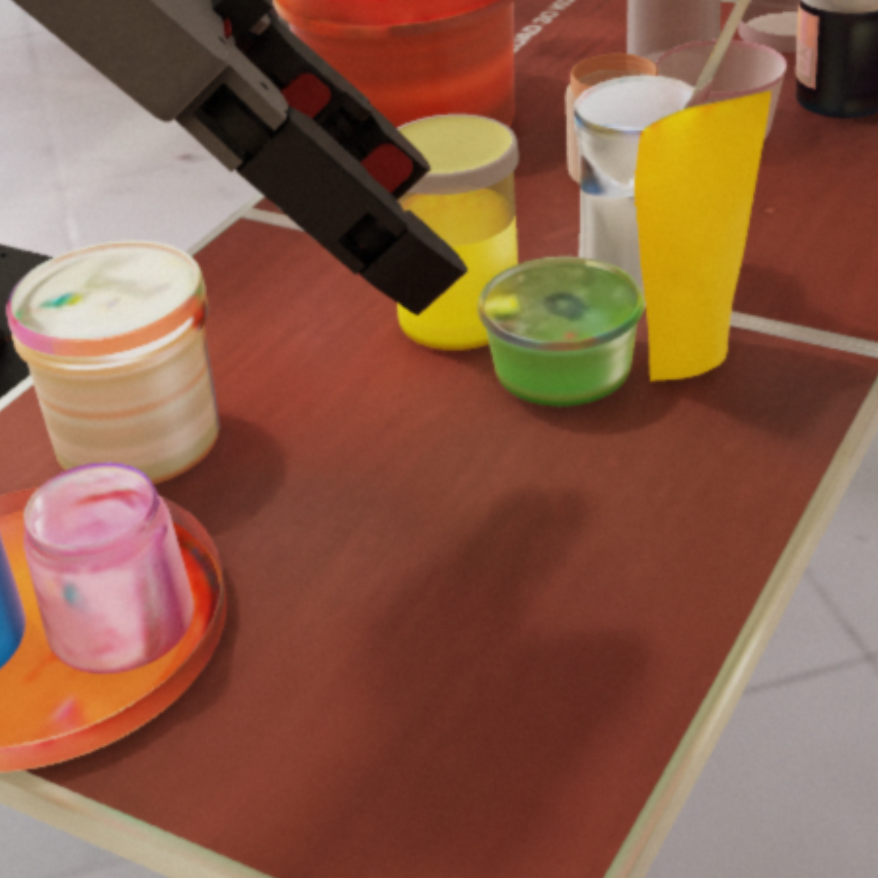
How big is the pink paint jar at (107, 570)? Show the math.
Real size ≈ 12.7 cm
Opposite edges: (81, 465), (132, 669)
Apparent size = √((132 - 81)² + (669 - 465)²) = 210 px
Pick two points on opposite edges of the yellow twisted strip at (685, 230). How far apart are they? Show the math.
Real size ≈ 20.3 cm
Opposite edges: (661, 379), (707, 103)
Apparent size = √((707 - 661)² + (379 - 103)²) = 280 px
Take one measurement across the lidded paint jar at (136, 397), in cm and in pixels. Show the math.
Real size ≈ 11.8 cm
Opposite edges: (44, 417), (213, 381)
Apparent size = √((213 - 44)² + (417 - 381)²) = 173 px
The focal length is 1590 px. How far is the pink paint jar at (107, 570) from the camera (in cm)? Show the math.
Distance from the camera = focal length × real size / apparent size = 1590 × 12.7 / 210 = 96.2 cm
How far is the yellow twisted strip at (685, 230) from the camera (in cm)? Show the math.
Distance from the camera = focal length × real size / apparent size = 1590 × 20.3 / 280 = 115.3 cm
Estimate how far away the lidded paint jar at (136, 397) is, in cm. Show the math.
Distance from the camera = focal length × real size / apparent size = 1590 × 11.8 / 173 = 108.5 cm
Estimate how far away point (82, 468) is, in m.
0.97
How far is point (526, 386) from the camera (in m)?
1.15
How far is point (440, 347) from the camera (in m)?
1.22
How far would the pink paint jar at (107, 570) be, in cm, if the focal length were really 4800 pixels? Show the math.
Distance from the camera = focal length × real size / apparent size = 4800 × 12.7 / 210 = 290.3 cm
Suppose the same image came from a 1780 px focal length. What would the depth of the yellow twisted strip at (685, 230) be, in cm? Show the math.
Distance from the camera = focal length × real size / apparent size = 1780 × 20.3 / 280 = 129.1 cm
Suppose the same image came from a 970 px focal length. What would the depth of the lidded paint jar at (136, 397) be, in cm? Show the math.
Distance from the camera = focal length × real size / apparent size = 970 × 11.8 / 173 = 66.2 cm
